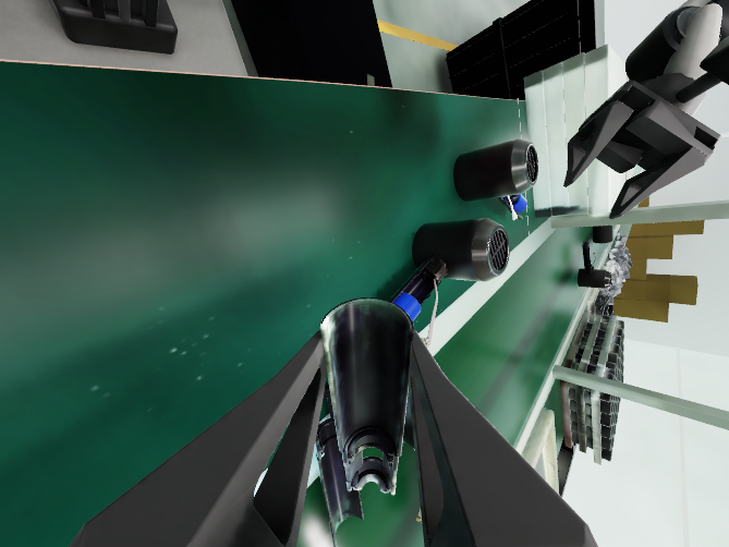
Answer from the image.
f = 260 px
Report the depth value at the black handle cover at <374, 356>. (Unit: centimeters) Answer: about 13.0 centimeters
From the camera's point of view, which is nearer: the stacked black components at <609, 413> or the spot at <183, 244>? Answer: the spot at <183, 244>
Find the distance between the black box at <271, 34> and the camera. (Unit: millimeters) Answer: about 742 millimeters
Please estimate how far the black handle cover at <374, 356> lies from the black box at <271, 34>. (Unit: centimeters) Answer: about 98.0 centimeters
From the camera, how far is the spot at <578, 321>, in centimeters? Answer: about 100.1 centimeters
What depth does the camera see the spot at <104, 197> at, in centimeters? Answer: about 16.4 centimeters
